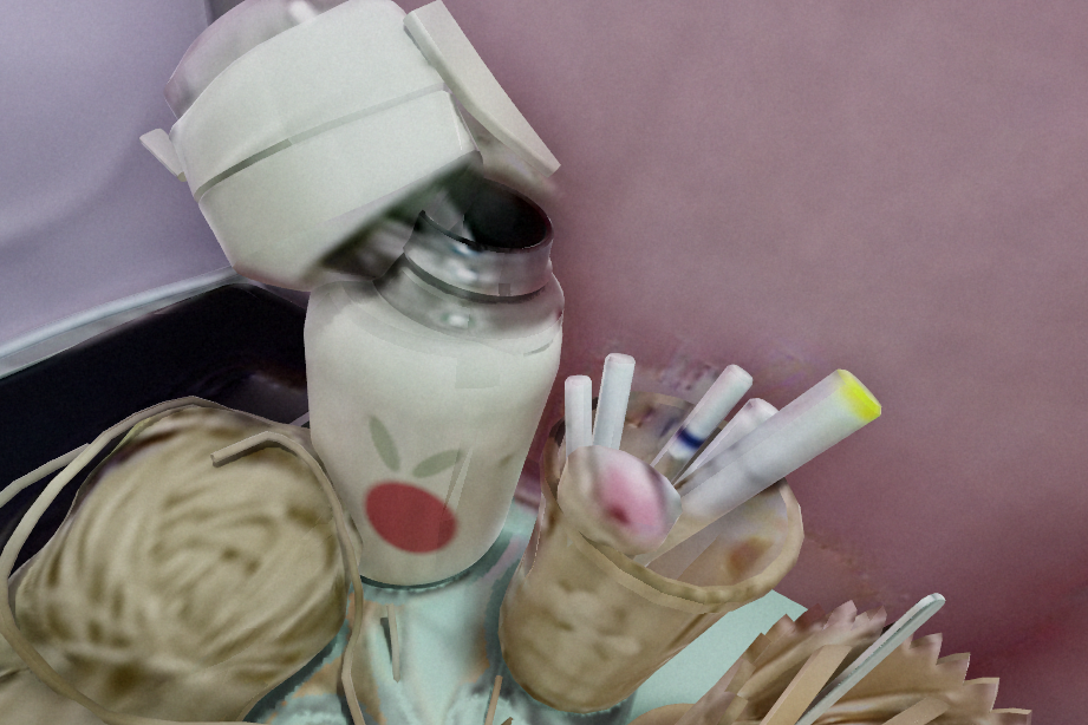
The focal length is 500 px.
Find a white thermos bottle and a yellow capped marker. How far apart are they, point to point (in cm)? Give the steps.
White thermos bottle: pixel (421, 389), depth ≈ 13.8 cm
Yellow capped marker: pixel (828, 411), depth ≈ 13.6 cm
Offset in the image plane ≈ 11.1 cm
Depth offset = 13.8 - 13.6 = 0.2 cm
Distance = sqrt(offset in the image plane^2 + depth offset^2) = sqrt(11.1^2 + 0.2^2) = 11.1 cm
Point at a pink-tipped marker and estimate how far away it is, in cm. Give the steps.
Pixel: (644, 498)
Opposite edges: (562, 473), (672, 527)
Apparent size = sqrt((672 - 562)^2 + (527 - 473)^2) = 123 px
Physical size ≈ 3.1 cm
Depth = focal length * physical size / apparent size = 500 * 3.1 / 123 = 12.6 cm
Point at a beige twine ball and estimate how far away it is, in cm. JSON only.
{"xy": [176, 601], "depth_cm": 13.1}
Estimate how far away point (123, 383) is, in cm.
20.0
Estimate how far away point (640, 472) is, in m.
0.130
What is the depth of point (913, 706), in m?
0.150
